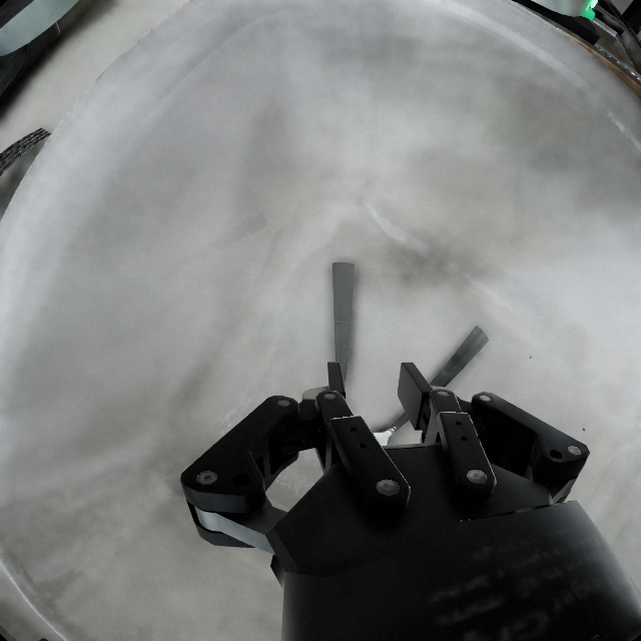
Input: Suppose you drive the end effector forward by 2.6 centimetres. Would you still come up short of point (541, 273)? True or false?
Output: True
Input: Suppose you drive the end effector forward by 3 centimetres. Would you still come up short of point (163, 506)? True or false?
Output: False
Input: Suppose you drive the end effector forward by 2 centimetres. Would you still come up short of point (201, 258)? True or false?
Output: False
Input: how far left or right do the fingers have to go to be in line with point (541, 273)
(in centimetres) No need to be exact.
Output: Right by 15 centimetres
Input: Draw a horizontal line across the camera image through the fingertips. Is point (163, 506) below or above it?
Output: Below
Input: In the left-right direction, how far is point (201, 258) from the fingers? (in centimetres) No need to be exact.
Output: Left by 9 centimetres
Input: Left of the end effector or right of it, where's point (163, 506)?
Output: Left
